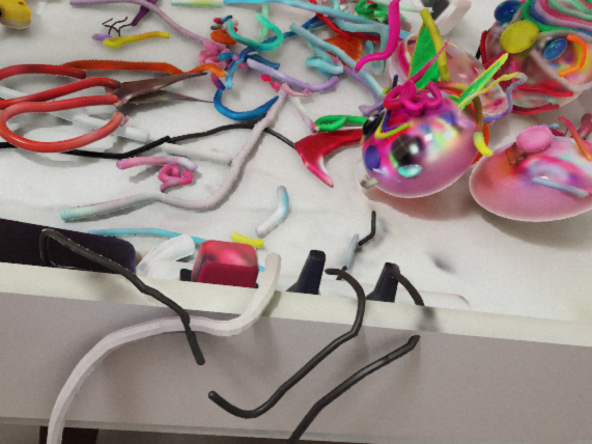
More than 100 cm between the camera and the long pale pipe cleaner near [95, 211]?
1. No
2. Yes
Answer: 1
How far away from the viewer does the red handled scissors near [118, 98] sit?
1. 23 cm
2. 33 cm
3. 46 cm
Answer: 3
Would the pale cable near [149, 329] be farther from the viewpoint than the yellow bent cord near [118, 42]?
1. No
2. Yes
Answer: 1
Is the turquoise pipe cleaner near [249, 43] farther from the camera than the pink egg-shaped craft near [550, 169]?
1. Yes
2. No
Answer: 1
